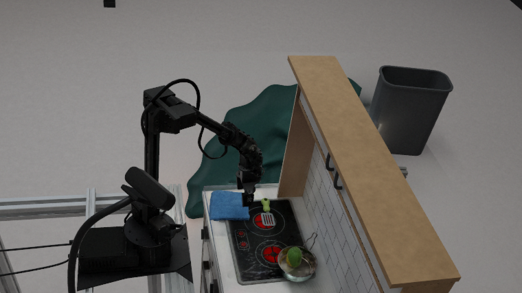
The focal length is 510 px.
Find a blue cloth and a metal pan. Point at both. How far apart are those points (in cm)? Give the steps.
Blue cloth: pixel (226, 200), depth ~ 136.3 cm
Metal pan: pixel (310, 267), depth ~ 124.7 cm
Offset across the image ~ 27.3 cm
Depth offset = 136.3 - 124.7 = 11.6 cm
Distance = sqrt(offset across the image**2 + depth offset**2) = sqrt(27.3**2 + 11.6**2) = 29.7 cm
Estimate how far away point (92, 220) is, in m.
0.759
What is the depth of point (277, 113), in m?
2.418
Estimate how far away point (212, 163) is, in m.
2.119
